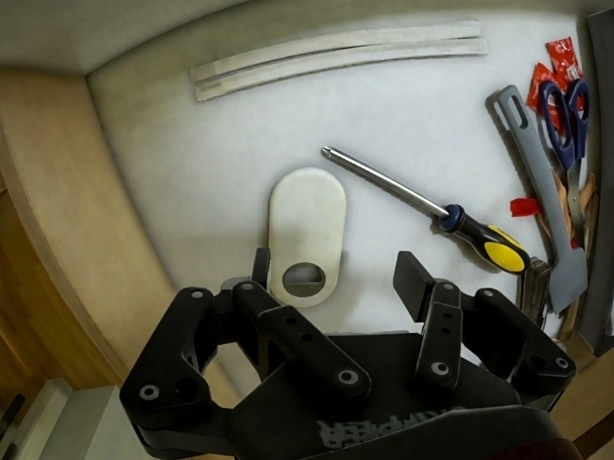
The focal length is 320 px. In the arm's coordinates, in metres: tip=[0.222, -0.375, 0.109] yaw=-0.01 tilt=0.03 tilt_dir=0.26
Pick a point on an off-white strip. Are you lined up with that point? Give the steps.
Off-white strip: pixel (349, 37)
Where the gripper would land: (320, 231)
Offset right in the picture: about 0.012 m
Offset up in the picture: about 0.129 m
Picture right, in the arm's axes = (cos(yaw), sin(yaw)) = (cos(-0.01), sin(-0.01)) = (1.000, -0.010)
Picture up, in the arm's axes = (-sin(yaw), cos(yaw)) = (0.010, 1.000)
Move = offset right * picture right + offset up * picture up = 0.012 * (1.000, -0.010) + 0.129 * (0.010, 1.000) = (0.013, 0.129) m
Goal = tip + move = (0.222, -0.375) + (0.013, 0.129) = (0.235, -0.246) m
Distance to move = sqrt(0.013^2 + 0.129^2) = 0.130 m
Lined up (within 0.02 m)? 0.130 >= 0.02, so no
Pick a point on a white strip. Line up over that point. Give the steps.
White strip: pixel (353, 53)
Where the gripper would land: (320, 231)
Offset right in the picture: about 0.014 m
Offset up in the picture: about 0.118 m
Picture right, in the arm's axes = (cos(yaw), sin(yaw)) = (cos(-0.01), sin(-0.01)) = (1.000, -0.010)
Picture up, in the arm's axes = (-sin(yaw), cos(yaw)) = (0.010, 1.000)
Move = offset right * picture right + offset up * picture up = 0.014 * (1.000, -0.010) + 0.118 * (0.010, 1.000) = (0.015, 0.118) m
Goal = tip + move = (0.222, -0.375) + (0.015, 0.118) = (0.237, -0.257) m
Distance to move = sqrt(0.015^2 + 0.118^2) = 0.119 m
Lined up to begin with (within 0.02 m)? 0.119 >= 0.02, so no
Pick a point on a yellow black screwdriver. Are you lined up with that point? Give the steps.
Yellow black screwdriver: pixel (495, 248)
Where the gripper would land: (320, 231)
Offset right in the picture: about 0.133 m
Offset up in the picture: about -0.003 m
Picture right, in the arm's axes = (cos(yaw), sin(yaw)) = (cos(-0.01), sin(-0.01)) = (1.000, -0.010)
Picture up, in the arm's axes = (-sin(yaw), cos(yaw)) = (0.010, 1.000)
Move = offset right * picture right + offset up * picture up = 0.133 * (1.000, -0.010) + (-0.003) * (0.010, 1.000) = (0.133, -0.004) m
Goal = tip + move = (0.222, -0.375) + (0.133, -0.004) = (0.355, -0.379) m
Distance to move = sqrt(0.133^2 + (-0.004)^2) = 0.133 m
Lined up (within 0.02 m)? 0.133 >= 0.02, so no
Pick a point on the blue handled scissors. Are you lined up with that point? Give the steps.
Blue handled scissors: pixel (577, 152)
Where the gripper would land: (320, 231)
Offset right in the picture: about 0.227 m
Offset up in the picture: about 0.085 m
Picture right, in the arm's axes = (cos(yaw), sin(yaw)) = (cos(-0.01), sin(-0.01)) = (1.000, -0.010)
Picture up, in the arm's axes = (-sin(yaw), cos(yaw)) = (0.010, 1.000)
Move = offset right * picture right + offset up * picture up = 0.227 * (1.000, -0.010) + 0.085 * (0.010, 1.000) = (0.228, 0.083) m
Goal = tip + move = (0.222, -0.375) + (0.228, 0.083) = (0.450, -0.292) m
Distance to move = sqrt(0.228^2 + 0.083^2) = 0.243 m
Lined up (within 0.02 m)? 0.243 >= 0.02, so no
